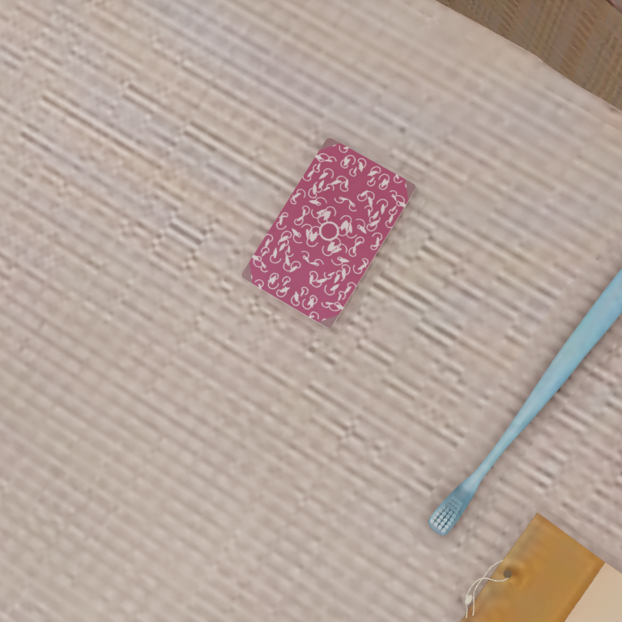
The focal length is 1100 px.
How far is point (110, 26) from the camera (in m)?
0.643
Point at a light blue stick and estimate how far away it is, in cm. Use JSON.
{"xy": [560, 372], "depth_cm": 58.1}
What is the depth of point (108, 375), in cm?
60.2
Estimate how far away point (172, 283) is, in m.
0.610
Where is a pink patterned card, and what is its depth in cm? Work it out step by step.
Pixel: (333, 214)
Edge pixels: (284, 303), (371, 160)
Span in the image = sqrt((371 - 284)**2 + (303 - 160)**2) = 167 px
Actual span ~ 9.5 cm
Distance = focal length * actual span / span in the image = 1100 * 9.5 / 167 = 62.6 cm
